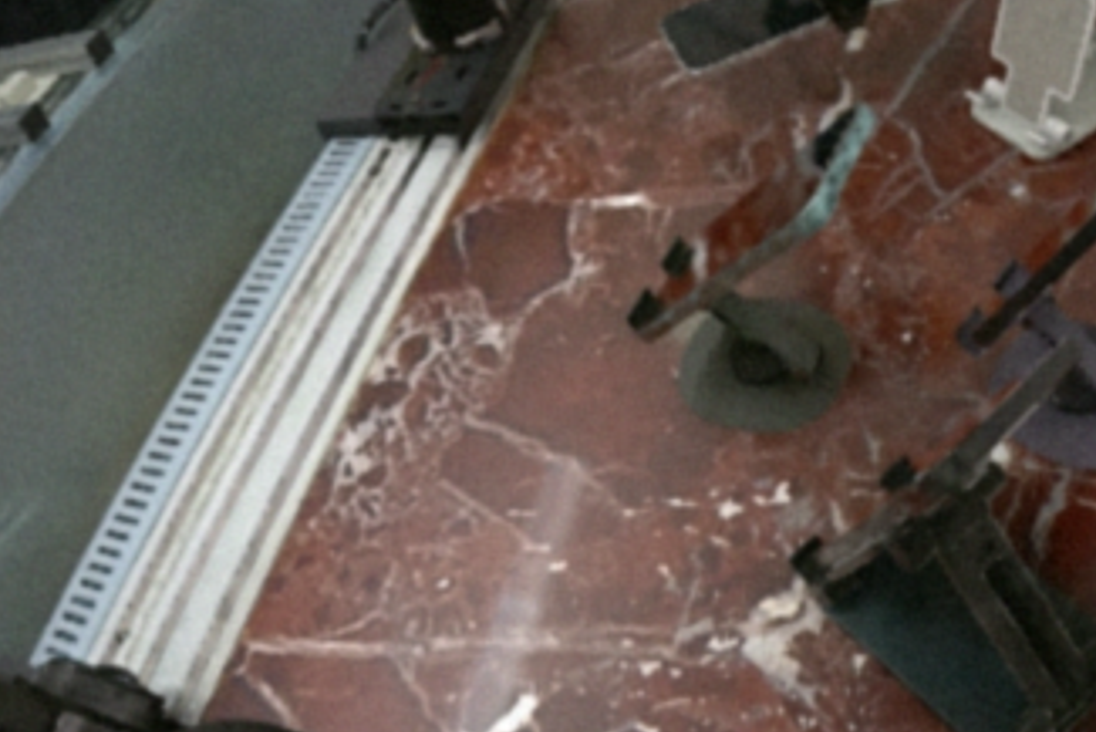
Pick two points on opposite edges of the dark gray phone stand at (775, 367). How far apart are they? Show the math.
Real size ≈ 8.1 cm
Edge pixels: (685, 352), (842, 378)
Size in the image = √((842 − 685)² + (378 − 352)²) = 159 px
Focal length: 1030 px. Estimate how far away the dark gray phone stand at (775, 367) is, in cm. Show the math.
Depth = focal length × real size ÷ size in the image = 1030 × 8.1 ÷ 159 = 52.5 cm
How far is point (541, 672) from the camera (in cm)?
42.8
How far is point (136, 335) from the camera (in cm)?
66.3
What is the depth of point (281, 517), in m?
0.518
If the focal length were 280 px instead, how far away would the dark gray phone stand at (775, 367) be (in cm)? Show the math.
Depth = focal length × real size ÷ size in the image = 280 × 8.1 ÷ 159 = 14.3 cm
